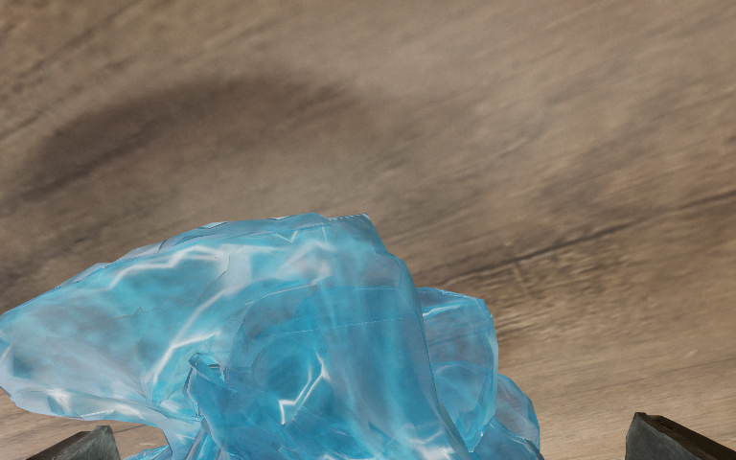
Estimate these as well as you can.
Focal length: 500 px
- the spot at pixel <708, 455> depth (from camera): 7.2 centimeters
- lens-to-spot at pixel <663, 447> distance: 8.1 centimeters
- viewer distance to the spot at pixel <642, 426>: 8.7 centimeters
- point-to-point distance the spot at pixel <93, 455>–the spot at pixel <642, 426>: 9.4 centimeters
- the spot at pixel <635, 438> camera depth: 8.9 centimeters
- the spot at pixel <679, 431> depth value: 8.1 centimeters
